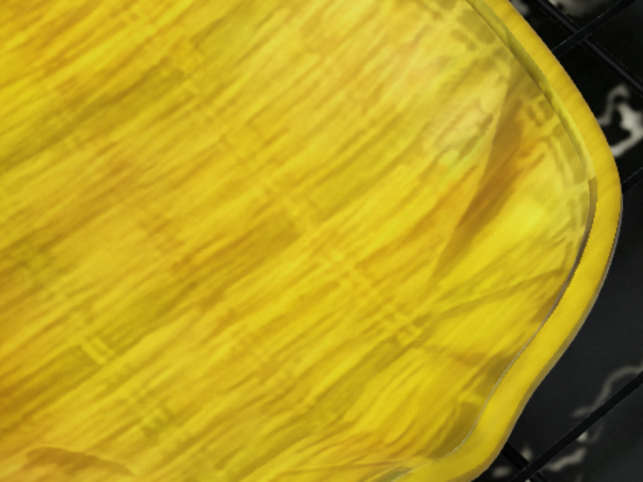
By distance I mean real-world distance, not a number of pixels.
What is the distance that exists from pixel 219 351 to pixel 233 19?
0.08m

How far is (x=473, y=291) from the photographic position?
0.49 metres

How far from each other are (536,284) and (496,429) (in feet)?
0.14

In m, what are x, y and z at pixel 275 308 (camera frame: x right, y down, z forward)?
(-0.009, 0.014, 0.501)

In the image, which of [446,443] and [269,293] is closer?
[446,443]

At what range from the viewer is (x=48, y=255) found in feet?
1.66

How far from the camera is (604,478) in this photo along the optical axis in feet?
1.71

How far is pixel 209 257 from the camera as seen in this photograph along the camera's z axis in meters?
0.51

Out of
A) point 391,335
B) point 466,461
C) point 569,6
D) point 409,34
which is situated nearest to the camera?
point 466,461

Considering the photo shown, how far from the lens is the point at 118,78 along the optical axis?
53.1 centimetres

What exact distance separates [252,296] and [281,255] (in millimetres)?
12

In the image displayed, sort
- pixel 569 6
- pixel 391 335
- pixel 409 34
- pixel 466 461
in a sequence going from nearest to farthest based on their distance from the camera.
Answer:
pixel 466 461 < pixel 391 335 < pixel 409 34 < pixel 569 6

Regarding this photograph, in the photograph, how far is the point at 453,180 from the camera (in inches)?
20.15

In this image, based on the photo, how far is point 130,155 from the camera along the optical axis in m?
0.52

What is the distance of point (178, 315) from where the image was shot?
500mm

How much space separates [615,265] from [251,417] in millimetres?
110

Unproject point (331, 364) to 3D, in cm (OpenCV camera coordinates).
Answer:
(0.2, 2.5, 48.8)

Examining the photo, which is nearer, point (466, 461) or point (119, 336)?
point (466, 461)

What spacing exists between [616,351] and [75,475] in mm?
133

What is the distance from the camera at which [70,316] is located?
49.8 centimetres

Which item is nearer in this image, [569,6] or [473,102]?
[473,102]

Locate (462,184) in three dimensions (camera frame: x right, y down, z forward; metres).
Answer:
(0.029, -0.012, 0.511)

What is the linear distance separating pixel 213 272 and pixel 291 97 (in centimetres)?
4.5
